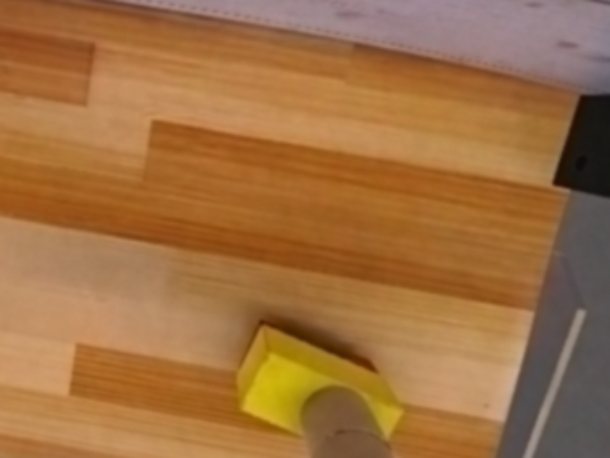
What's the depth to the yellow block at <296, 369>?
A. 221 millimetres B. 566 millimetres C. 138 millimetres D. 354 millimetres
A. 221 millimetres
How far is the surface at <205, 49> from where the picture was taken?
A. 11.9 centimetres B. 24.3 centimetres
B. 24.3 centimetres
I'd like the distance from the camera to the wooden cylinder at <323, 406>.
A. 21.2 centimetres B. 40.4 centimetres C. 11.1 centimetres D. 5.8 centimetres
A. 21.2 centimetres
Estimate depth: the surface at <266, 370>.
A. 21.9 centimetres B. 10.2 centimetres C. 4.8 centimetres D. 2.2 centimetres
A. 21.9 centimetres
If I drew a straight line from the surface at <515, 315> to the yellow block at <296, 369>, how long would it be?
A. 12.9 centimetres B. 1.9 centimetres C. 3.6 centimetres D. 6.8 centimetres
A. 12.9 centimetres
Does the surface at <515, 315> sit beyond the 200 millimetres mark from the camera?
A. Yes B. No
A. Yes
